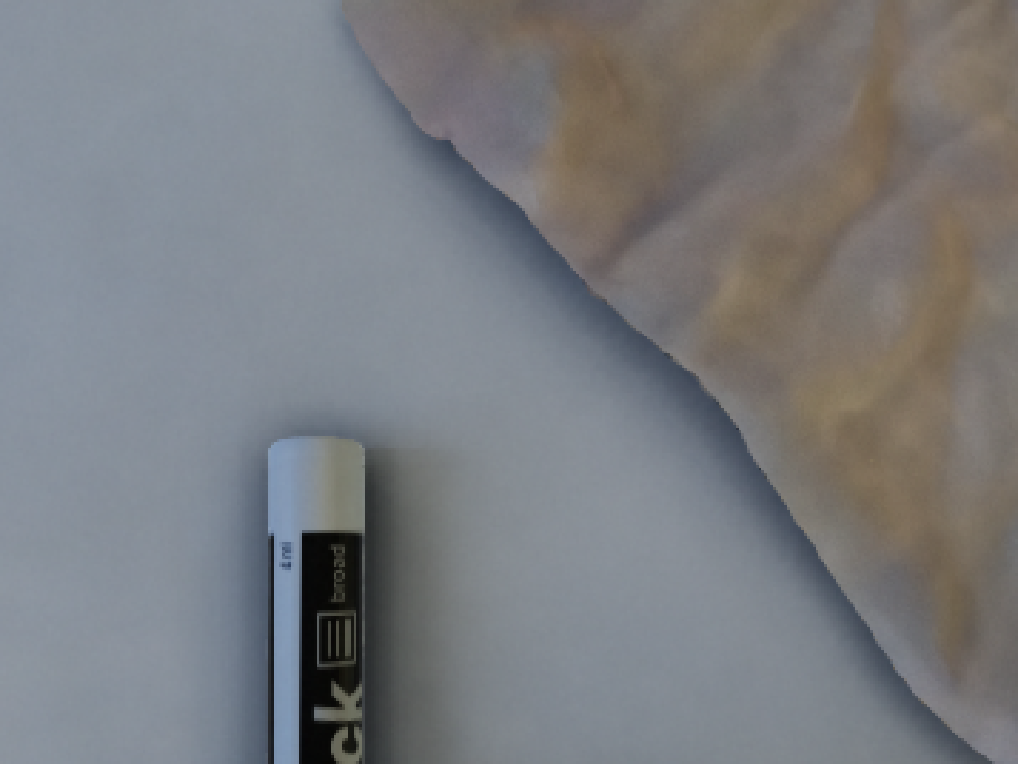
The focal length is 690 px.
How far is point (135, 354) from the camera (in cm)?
14.8
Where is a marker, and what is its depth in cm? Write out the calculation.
Location: (326, 742)
Endpoints: (268, 708), (364, 708)
Apparent size = 364 - 268 = 96 px
Physical size ≈ 1.7 cm
Depth = focal length × physical size / apparent size = 690 × 1.7 / 96 = 12.2 cm
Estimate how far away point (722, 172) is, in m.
0.149
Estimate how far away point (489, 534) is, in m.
0.144
